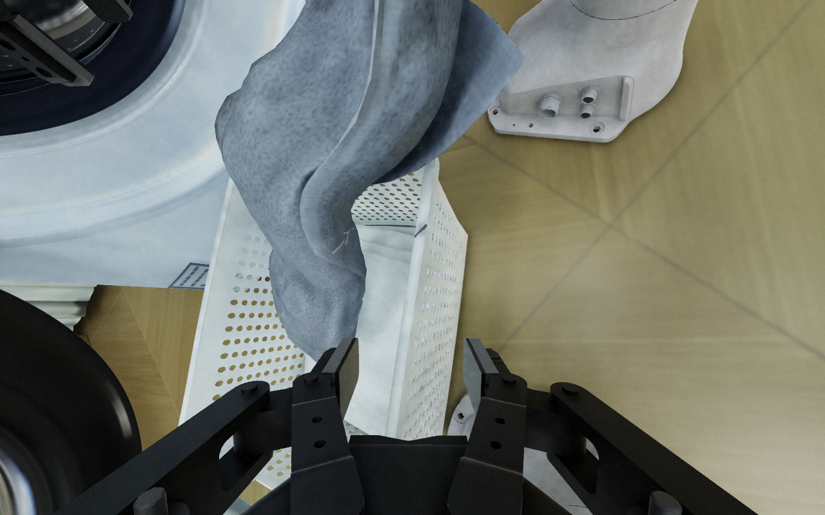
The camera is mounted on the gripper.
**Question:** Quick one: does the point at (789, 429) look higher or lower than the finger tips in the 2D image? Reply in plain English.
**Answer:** In the 2D image, the point at (789, 429) appears lower than the finger tips.

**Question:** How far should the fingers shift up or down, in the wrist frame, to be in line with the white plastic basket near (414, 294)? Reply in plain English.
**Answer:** The white plastic basket near (414, 294) is 0.4 inches up.

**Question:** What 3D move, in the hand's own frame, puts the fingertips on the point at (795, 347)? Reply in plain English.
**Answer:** The TCP reaches the point at (795, 347) after a tool-frame translation of 14.3 inches to the right, 2.1 inches down and 5.5 inches forward.

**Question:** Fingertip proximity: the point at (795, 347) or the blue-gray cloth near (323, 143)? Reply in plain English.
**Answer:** I'd say the blue-gray cloth near (323, 143).

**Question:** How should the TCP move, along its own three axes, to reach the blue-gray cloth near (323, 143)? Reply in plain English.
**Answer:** Using the gripper's own axes, the move from the fingertips to the blue-gray cloth near (323, 143) is 1.7 inches to the left, 4.1 inches up and 0.8 inches forward.

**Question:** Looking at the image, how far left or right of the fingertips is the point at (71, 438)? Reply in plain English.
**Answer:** My estimate is 12.3 inches to the left.

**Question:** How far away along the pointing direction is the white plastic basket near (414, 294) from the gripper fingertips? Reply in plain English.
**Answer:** That'd be 3.2 inches.

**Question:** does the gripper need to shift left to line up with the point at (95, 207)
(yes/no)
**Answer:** Yes

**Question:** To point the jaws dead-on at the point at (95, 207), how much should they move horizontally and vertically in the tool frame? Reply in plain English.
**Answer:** To center the point at (95, 207) on the tool axis, the gripper moves 13.3 inches to the left and 3.1 inches up.

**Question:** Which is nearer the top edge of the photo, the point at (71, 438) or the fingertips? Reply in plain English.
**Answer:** The fingertips are nearer the top of the photo than the point at (71, 438).

